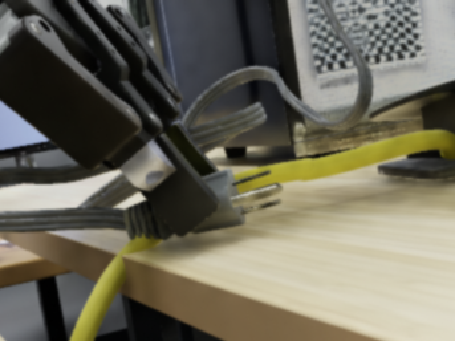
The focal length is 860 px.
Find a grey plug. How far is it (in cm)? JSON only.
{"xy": [223, 181], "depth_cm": 35.4}
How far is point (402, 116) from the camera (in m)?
0.46
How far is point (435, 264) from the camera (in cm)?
25.2
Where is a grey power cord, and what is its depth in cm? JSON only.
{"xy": [33, 222], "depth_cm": 37.8}
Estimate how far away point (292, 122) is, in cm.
58.0
